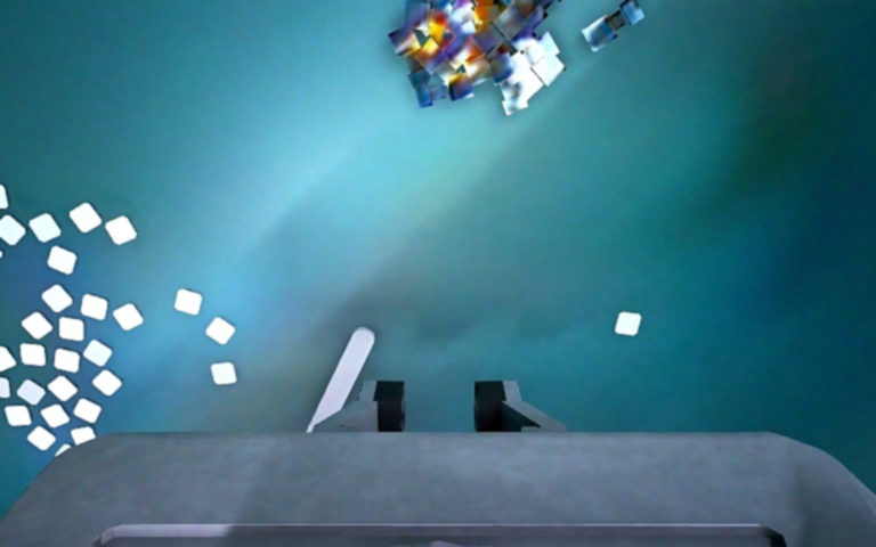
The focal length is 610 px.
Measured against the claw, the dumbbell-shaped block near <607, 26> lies right.
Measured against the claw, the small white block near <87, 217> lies left.
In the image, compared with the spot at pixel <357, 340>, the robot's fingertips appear lower.
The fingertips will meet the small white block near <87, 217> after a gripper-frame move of 134 mm to the left, 59 mm up and 33 mm forward.
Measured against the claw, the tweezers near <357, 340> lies left.
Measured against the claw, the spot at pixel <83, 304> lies left.
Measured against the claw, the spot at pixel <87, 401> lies left.
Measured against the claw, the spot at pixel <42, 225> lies left.
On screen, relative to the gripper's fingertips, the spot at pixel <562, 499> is lower.
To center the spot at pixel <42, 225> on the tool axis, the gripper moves 152 mm to the left and 56 mm up.
